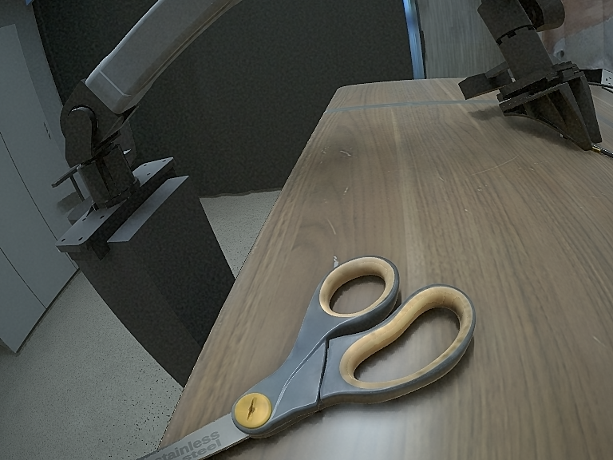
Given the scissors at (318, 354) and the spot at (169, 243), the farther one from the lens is the spot at (169, 243).
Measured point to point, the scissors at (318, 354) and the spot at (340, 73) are 1.754 m apart.
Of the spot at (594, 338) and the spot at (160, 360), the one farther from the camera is the spot at (160, 360).
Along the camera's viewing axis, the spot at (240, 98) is 1.836 m out.
